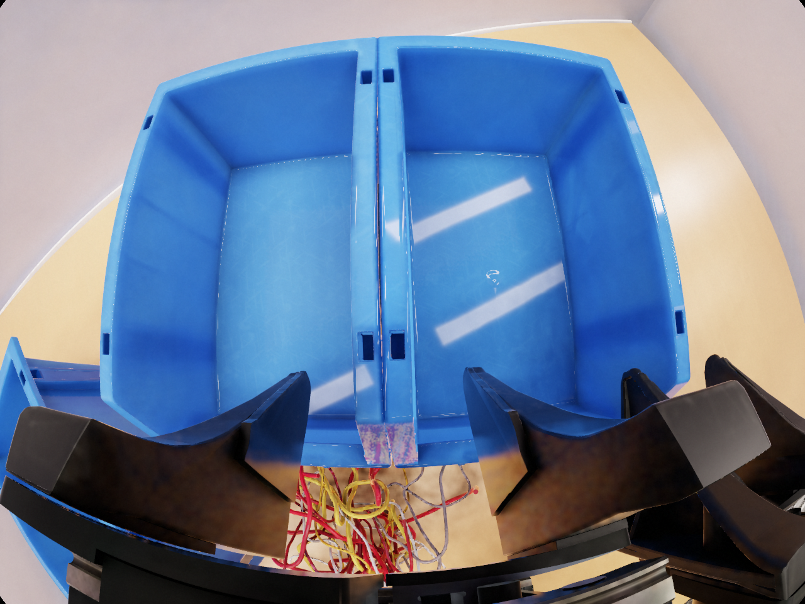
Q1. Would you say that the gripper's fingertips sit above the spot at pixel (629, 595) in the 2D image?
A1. Yes.

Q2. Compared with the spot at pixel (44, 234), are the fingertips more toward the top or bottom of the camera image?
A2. The fingertips are closer to the bottom edge than the spot at pixel (44, 234).

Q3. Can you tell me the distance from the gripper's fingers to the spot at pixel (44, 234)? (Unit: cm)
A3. Around 44 centimetres to the spot at pixel (44, 234).

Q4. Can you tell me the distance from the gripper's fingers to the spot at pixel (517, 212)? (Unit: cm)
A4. Around 18 centimetres to the spot at pixel (517, 212).

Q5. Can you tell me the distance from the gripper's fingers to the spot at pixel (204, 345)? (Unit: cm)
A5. Around 16 centimetres to the spot at pixel (204, 345).

